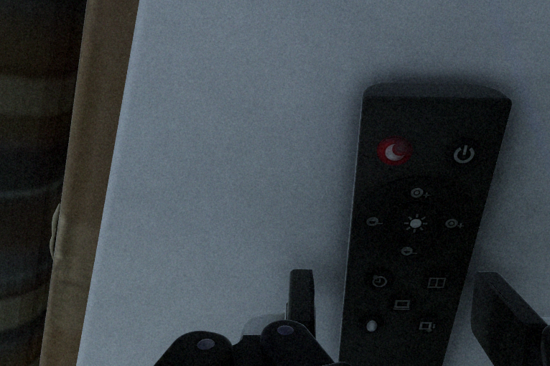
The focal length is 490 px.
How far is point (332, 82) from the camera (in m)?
0.138
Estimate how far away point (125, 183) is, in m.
0.158
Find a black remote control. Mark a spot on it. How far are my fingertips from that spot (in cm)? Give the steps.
Where the fingertips would meet: pixel (389, 291), depth: about 16.8 cm
Black remote control: pixel (443, 142), depth: about 13.1 cm
Ahead = object depth - fingertip depth = 13.1 - 16.8 = -3.7 cm
Right of the fingertips: about 0.7 cm
Down from the fingertips: about -4.8 cm
Total distance = sqrt(ahead^2 + right^2 + down^2) = sqrt((-3.7)^2 + 0.7^2 + (-4.8)^2) = 6.1 cm
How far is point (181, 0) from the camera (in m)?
0.128
